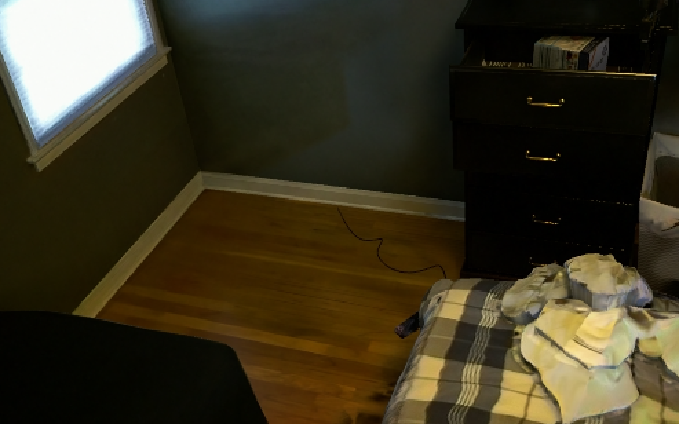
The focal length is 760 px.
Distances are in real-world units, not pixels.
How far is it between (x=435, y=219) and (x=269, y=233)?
81.2 cm

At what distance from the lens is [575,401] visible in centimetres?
189.5

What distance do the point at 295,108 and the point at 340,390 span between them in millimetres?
1414

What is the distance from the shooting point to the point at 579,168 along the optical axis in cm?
245.3

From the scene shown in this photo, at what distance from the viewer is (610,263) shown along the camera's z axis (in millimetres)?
2088

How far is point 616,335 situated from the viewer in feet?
6.541

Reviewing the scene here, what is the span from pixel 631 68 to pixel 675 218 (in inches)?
22.48

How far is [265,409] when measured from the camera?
2.796m

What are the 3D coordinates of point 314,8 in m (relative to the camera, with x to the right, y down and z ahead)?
(-0.107, -0.870, 3.264)

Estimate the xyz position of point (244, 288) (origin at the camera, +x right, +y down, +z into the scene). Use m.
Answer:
(-0.427, 0.344, 3.375)

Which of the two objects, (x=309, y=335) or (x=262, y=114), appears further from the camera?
(x=262, y=114)

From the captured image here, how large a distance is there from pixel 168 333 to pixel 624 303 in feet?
4.602

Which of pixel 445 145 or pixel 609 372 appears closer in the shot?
pixel 609 372

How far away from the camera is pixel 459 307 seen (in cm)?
226.1

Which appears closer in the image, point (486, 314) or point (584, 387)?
point (584, 387)

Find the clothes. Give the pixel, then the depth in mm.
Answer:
[586, 340], 1992 mm

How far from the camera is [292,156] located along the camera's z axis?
378.2cm

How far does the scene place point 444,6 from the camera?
305.6 centimetres
